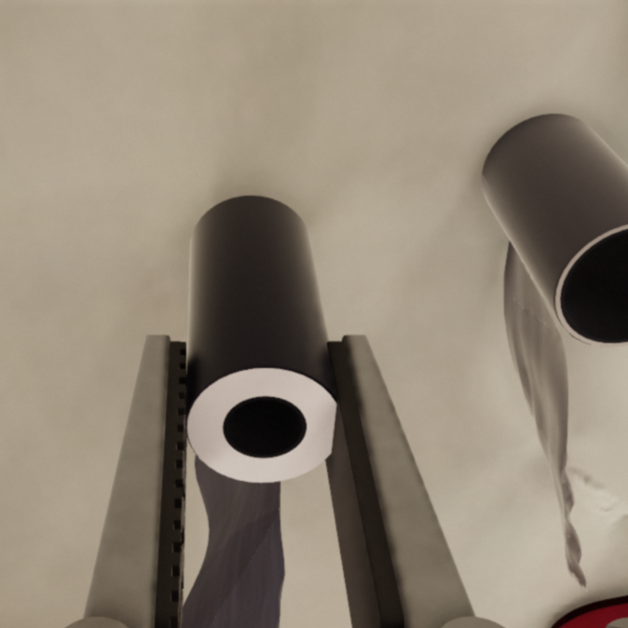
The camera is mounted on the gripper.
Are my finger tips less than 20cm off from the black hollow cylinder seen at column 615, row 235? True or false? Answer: true
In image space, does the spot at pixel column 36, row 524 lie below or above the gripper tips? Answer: below
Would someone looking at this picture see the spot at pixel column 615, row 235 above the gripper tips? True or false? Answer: true
